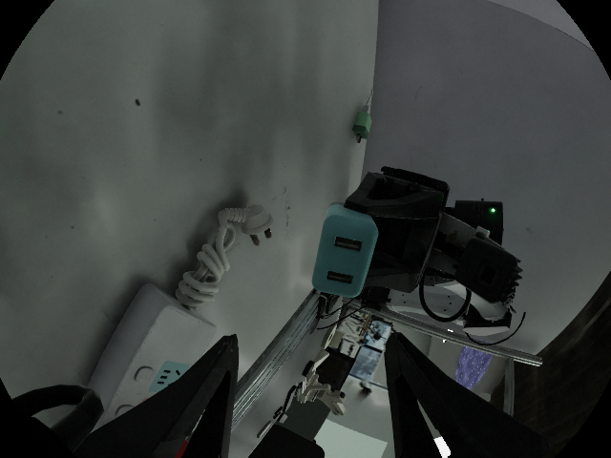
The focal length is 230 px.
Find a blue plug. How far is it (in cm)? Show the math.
Pixel: (348, 263)
Edges: (337, 294), (354, 210)
Size in the image = √((354 - 337)² + (294 - 210)²) = 86 px
True size ≈ 4.4 cm
Depth = focal length · true size / size in the image = 230 · 4.4 / 86 = 11.8 cm
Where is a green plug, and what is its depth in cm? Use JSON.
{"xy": [360, 121], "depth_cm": 41.8}
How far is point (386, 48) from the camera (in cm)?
44.0
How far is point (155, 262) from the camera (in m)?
0.15
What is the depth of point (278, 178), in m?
0.26
